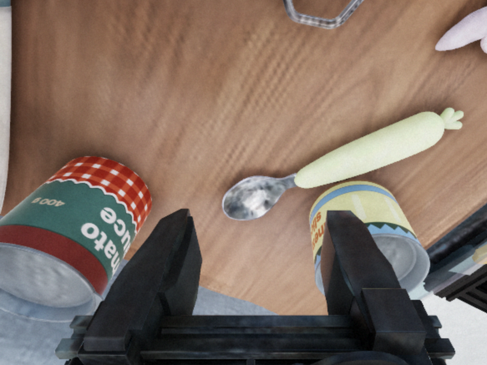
Could you work out how far sideways the hand needs to shift to line up with the surface at (459, 26)? (in inches) Answer in a sentence.
That's 3.6 inches to the right.
Looking at the image, how far left or right of the fingertips is the tomato sauce can located at (67, 253)? (in inches) Tell me briefly.
About 3.7 inches to the left.
Which way is the surface at (389, 131) from the gripper, left or right? Tell me briefly.
Right, judging by the image.
how far r the fingers from the surface at (180, 46)
(in inches) Tell me briefly.
Looks like 4.4 inches.
how far in front of the tool tip is the tomato sauce can located at (67, 253), along the approach
(in inches) Answer in a sentence.
I'd say 0.5 inches.
